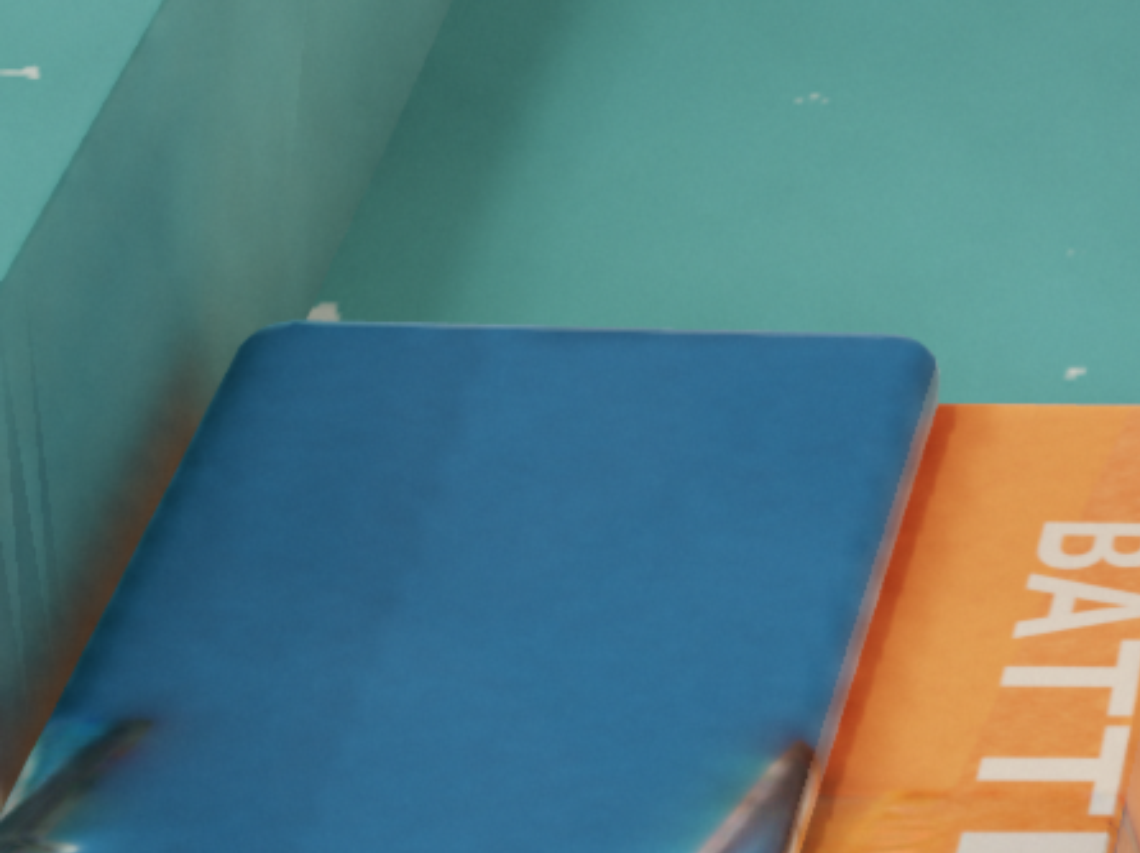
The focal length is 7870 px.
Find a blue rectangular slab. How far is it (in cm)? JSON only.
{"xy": [543, 803], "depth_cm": 78.0}
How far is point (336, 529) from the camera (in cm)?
83.9
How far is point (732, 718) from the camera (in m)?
0.796
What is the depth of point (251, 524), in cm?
84.1
